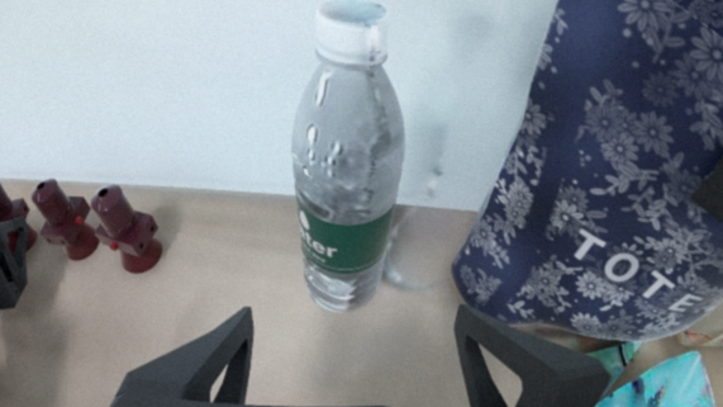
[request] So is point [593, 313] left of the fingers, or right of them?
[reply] Right, as far as I can tell.
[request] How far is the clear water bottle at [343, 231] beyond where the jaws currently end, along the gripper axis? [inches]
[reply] About 2.5 inches along the axis.
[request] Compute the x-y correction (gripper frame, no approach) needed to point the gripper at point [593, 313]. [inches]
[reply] You'd move 6.3 inches to the right and 1.4 inches down.
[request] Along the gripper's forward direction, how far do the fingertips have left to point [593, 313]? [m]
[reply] Point [593, 313]: 0.035 metres.
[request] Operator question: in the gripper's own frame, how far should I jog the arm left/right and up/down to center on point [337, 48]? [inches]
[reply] To center point [337, 48] on the tool axis, the gripper moves 0.3 inches to the left and 4.2 inches up.
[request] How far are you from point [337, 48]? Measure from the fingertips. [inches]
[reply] It's 4.4 inches.
